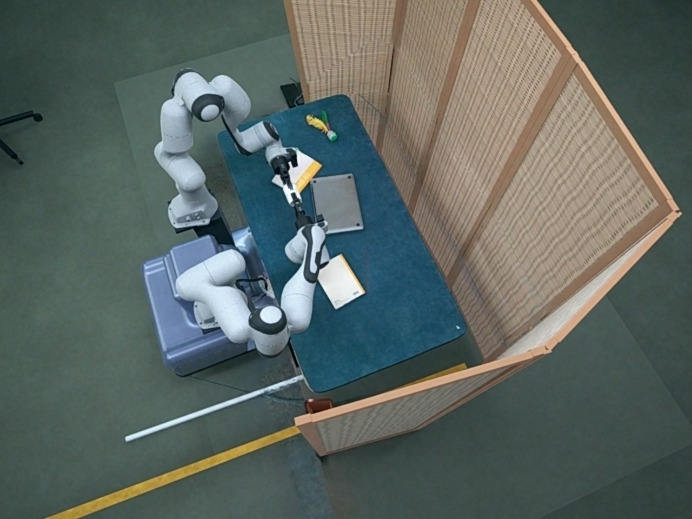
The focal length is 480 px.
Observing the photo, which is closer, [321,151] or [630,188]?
[630,188]

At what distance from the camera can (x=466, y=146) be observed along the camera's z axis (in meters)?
2.03

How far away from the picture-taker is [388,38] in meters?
2.34

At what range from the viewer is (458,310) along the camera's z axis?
6.687 ft

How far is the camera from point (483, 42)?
5.472 feet

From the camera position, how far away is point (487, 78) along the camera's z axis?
171.6 centimetres

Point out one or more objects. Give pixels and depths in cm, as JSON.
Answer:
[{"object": "silver gray laptop", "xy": [336, 188], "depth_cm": 226.0}, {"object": "white notebook", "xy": [343, 284], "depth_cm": 207.3}]

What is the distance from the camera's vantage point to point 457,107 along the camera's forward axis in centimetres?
199.3

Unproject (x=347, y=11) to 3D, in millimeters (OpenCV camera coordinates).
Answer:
(6, -1137, 2204)

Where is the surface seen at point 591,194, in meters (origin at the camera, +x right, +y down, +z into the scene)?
(0.700, -0.184, 1.372)

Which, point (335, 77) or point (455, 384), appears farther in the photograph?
point (335, 77)

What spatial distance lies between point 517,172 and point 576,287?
45.8 centimetres

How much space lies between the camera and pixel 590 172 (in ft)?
4.42

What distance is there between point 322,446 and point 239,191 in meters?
1.21

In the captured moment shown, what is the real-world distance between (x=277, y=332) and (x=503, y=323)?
3.901 ft

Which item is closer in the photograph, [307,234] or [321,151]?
[307,234]

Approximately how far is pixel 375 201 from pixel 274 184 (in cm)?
48.8

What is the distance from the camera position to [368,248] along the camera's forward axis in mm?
2153
